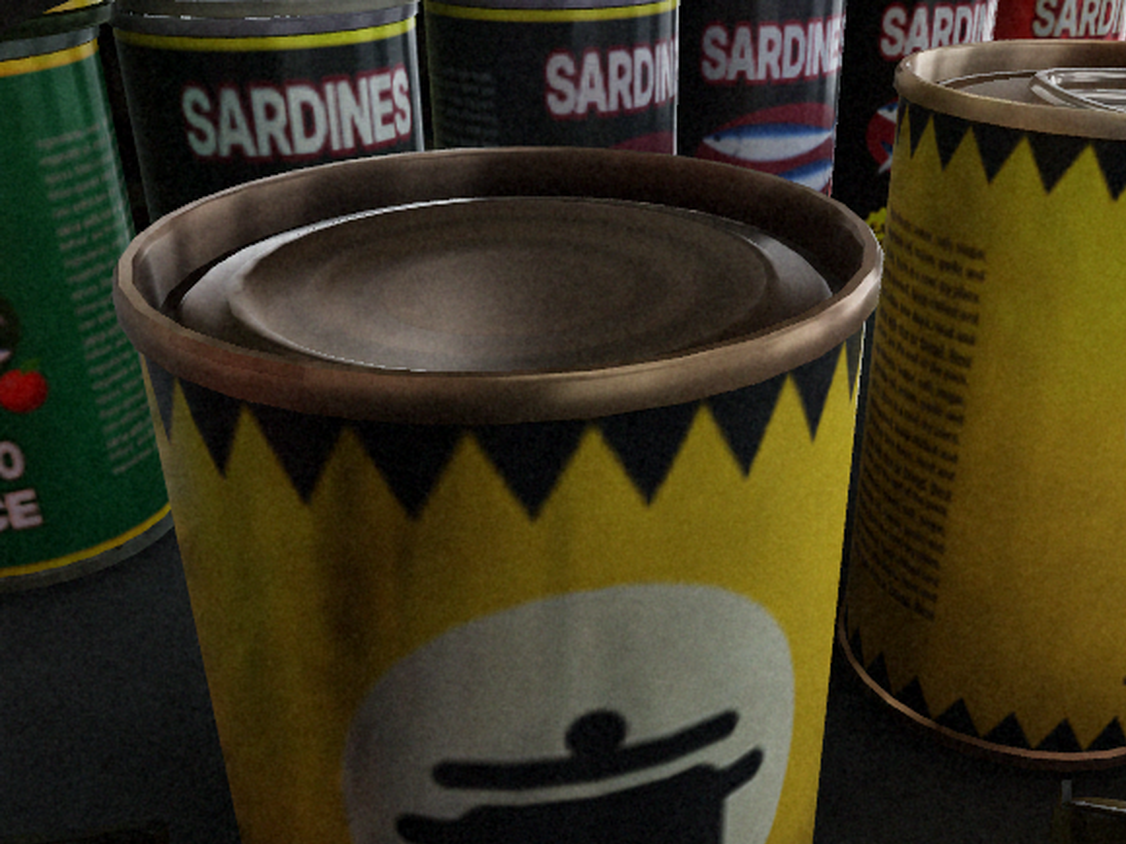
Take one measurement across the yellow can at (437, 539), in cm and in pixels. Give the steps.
Real span ≈ 4.5 cm
Edge pixels: (177, 539), (843, 539)
Span in pixels = 843 - 177 = 666 px
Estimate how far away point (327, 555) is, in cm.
6.9
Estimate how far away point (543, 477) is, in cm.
6.6
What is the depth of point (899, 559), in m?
0.16
